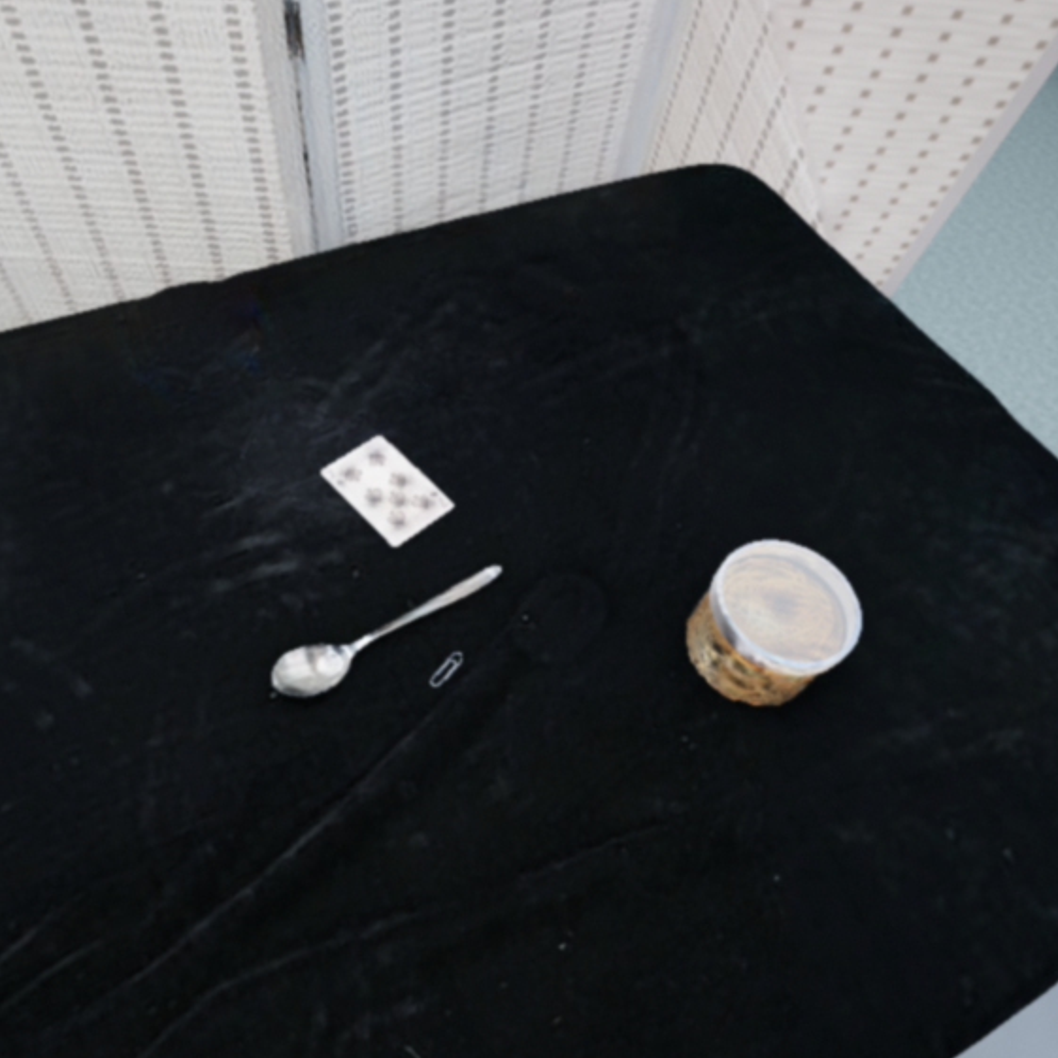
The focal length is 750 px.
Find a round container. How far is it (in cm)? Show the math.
Pixel: (764, 596)
Edges: (731, 554), (839, 661)
Size in the image = √((839 - 731)² + (661 - 554)²) = 152 px
True size ≈ 8.4 cm
Depth = focal length · true size / size in the image = 750 · 8.4 / 152 = 41.4 cm
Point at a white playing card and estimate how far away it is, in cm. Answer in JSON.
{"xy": [389, 487], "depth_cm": 53.5}
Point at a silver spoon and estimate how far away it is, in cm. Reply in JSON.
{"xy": [297, 672], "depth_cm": 45.3}
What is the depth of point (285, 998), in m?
0.37
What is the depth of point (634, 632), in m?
0.49
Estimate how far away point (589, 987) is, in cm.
38.1
